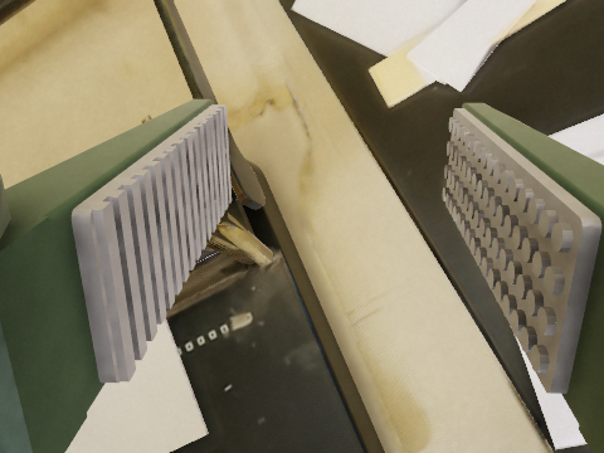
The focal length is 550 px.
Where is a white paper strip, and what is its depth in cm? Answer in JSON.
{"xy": [468, 35], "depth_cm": 33.8}
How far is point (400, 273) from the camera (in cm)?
33.4
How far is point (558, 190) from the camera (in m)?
0.063
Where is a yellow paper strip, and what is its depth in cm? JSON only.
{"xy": [393, 71], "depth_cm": 35.3}
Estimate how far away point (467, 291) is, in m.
0.324
